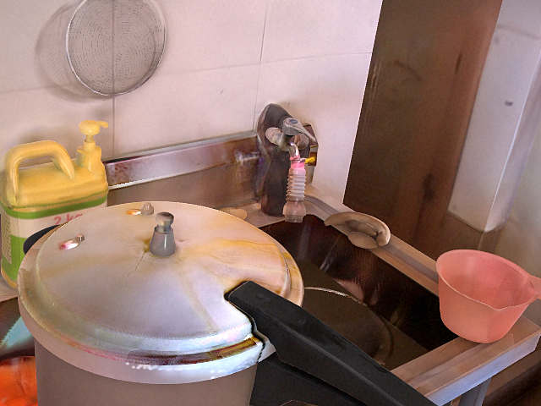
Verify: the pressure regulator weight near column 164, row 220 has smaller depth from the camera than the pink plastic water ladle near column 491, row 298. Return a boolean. True
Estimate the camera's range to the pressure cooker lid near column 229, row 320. Estimated at 68.9 centimetres.
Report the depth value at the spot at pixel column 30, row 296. Its depth is about 70.9 centimetres.
